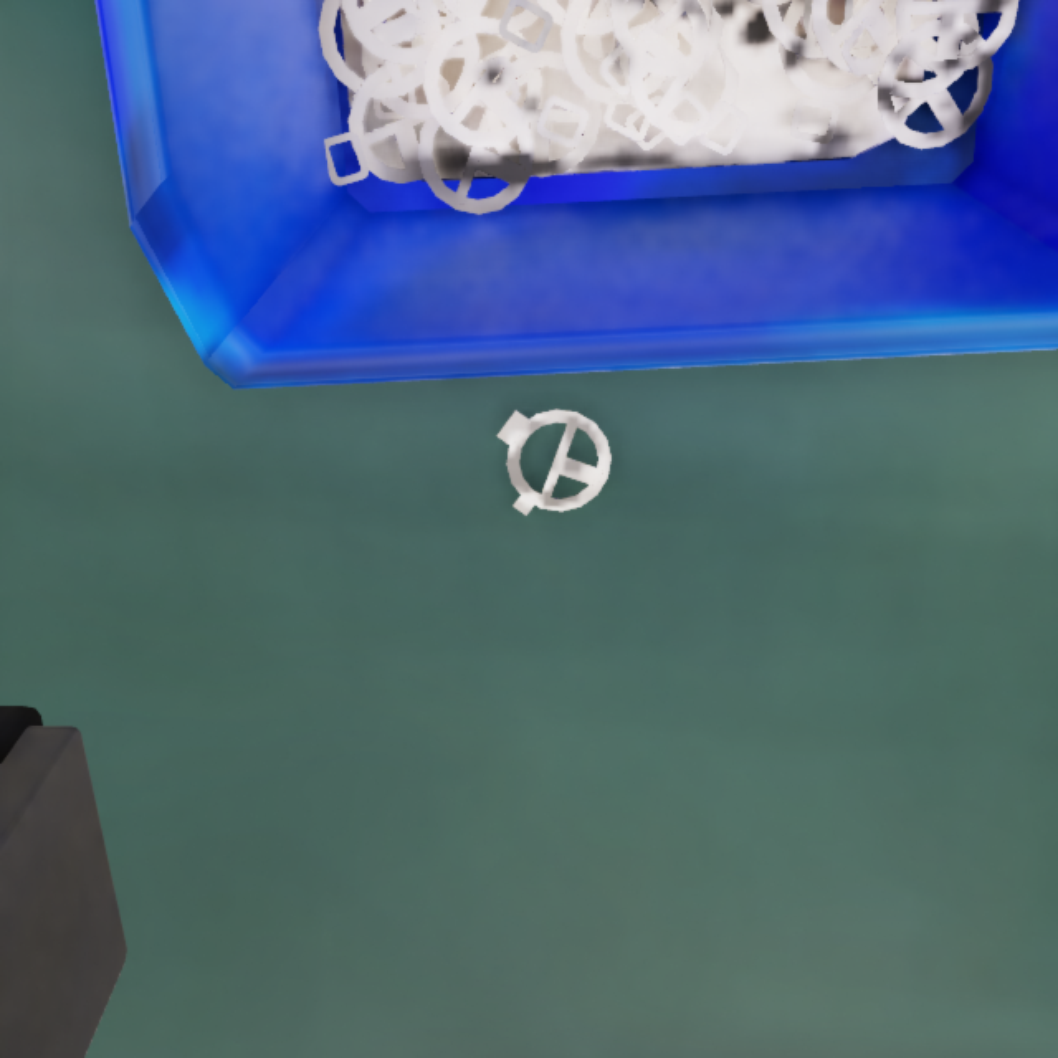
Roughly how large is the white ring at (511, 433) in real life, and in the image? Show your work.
Real span ≈ 1.6 cm
Edge pixels: (507, 468), (608, 444)
Apparent span = √((608 - 507)² + (468 - 444)²) = 104 px
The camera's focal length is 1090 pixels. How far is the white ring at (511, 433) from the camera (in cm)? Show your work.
Depth = focal length × real span / apparent span = 1090 × 1.6 / 104 = 16.8 cm
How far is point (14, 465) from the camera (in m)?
0.175
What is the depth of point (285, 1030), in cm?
20.9
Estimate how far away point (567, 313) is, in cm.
13.0
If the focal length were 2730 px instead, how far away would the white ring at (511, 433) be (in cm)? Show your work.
Depth = focal length × real span / apparent span = 2730 × 1.6 / 104 = 42.0 cm
